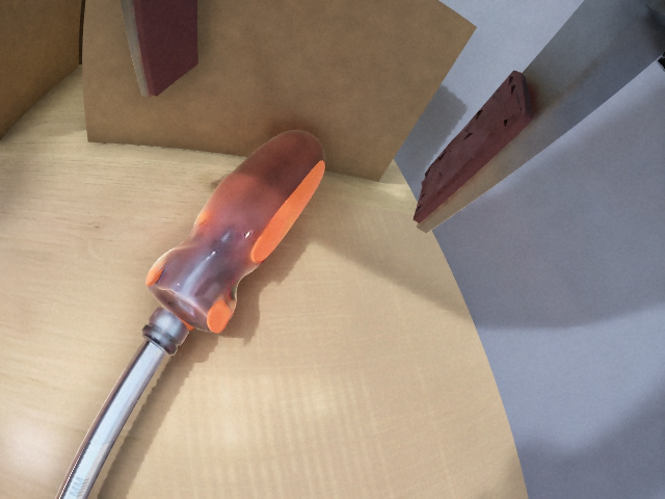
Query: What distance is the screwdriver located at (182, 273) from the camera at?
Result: about 6.3 cm
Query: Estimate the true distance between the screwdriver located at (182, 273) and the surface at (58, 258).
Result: about 5.6 cm
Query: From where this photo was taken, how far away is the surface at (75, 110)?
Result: about 10.7 cm
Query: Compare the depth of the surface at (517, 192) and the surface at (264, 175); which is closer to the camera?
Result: the surface at (264, 175)
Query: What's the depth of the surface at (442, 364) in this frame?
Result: about 10.3 cm
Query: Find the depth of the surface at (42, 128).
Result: about 9.0 cm
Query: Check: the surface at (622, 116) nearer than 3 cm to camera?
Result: no
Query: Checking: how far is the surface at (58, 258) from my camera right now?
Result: about 6.7 cm
